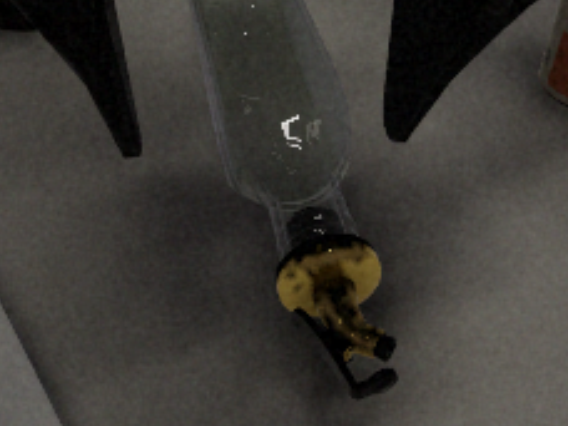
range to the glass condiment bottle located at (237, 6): 30 centimeters.
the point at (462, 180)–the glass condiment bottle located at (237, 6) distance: 13 centimeters.
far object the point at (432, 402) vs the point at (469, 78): The point at (469, 78).
